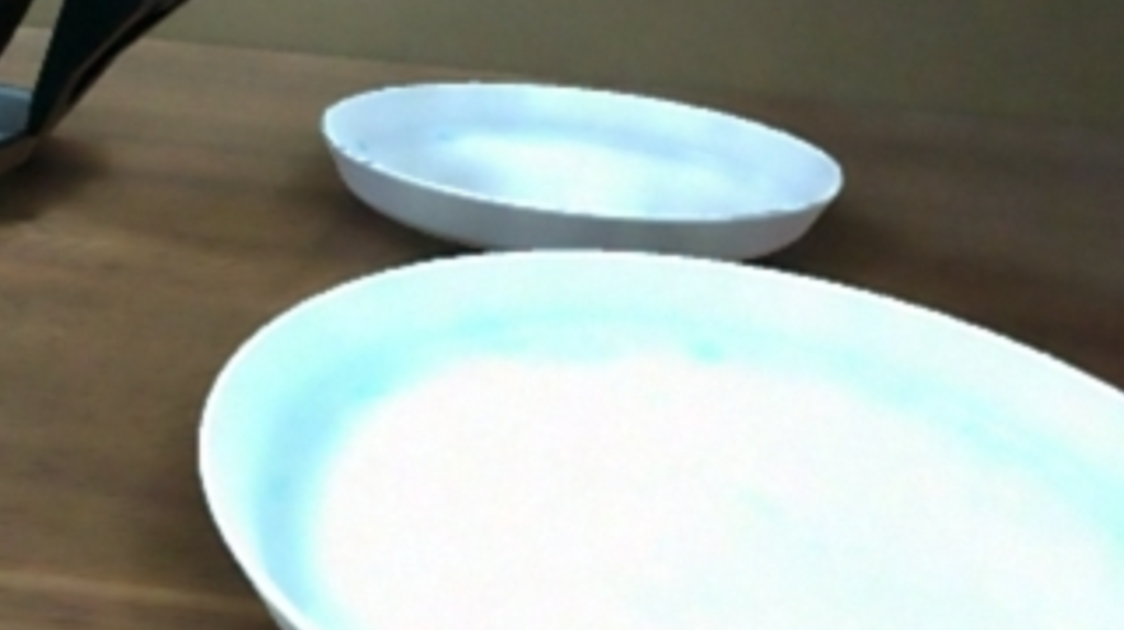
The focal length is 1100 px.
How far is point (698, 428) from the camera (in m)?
0.24
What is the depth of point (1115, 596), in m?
0.19
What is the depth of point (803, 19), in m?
0.63
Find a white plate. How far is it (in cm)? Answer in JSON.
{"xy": [446, 162], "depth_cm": 42.6}
